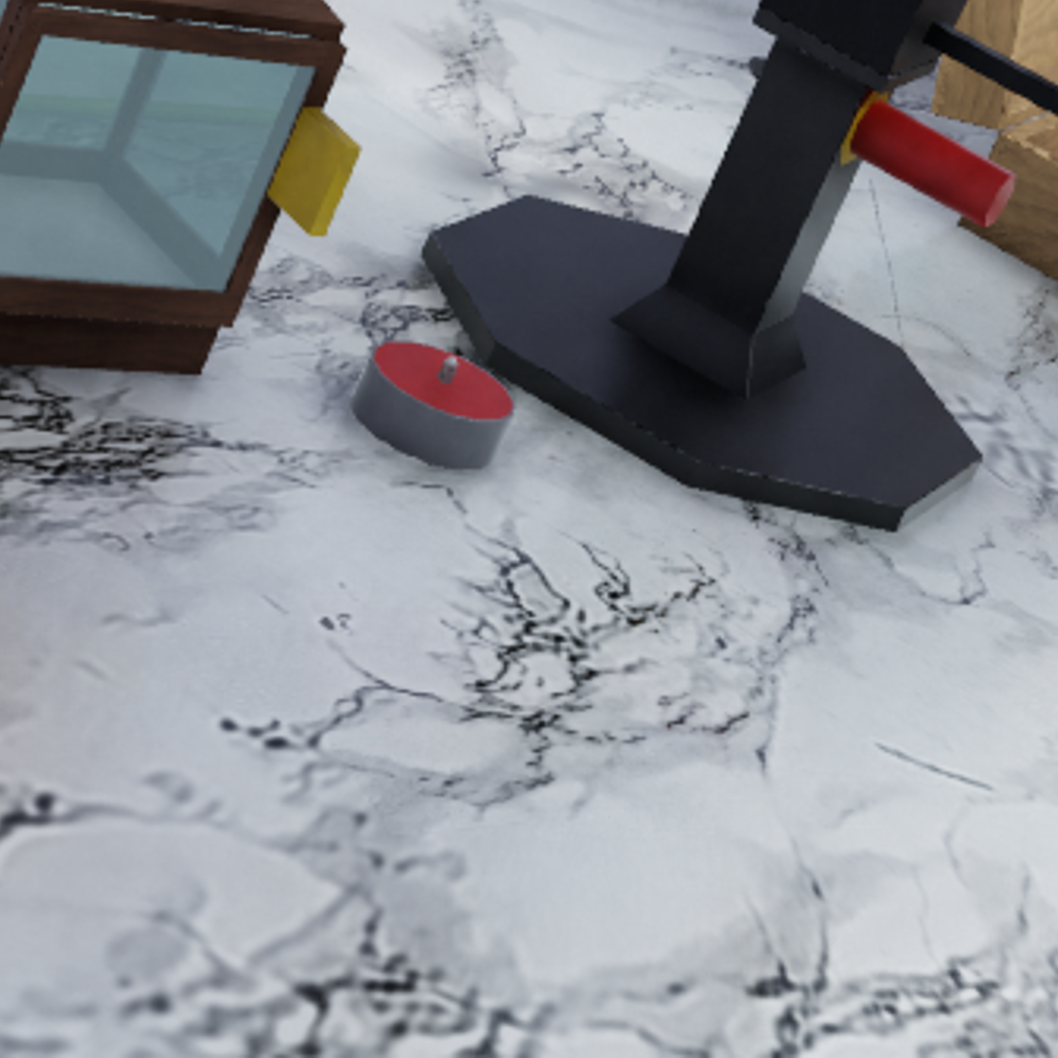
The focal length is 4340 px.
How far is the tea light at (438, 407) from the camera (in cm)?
104.4
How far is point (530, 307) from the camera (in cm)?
114.4
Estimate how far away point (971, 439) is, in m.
1.21
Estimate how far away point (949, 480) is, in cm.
115.1
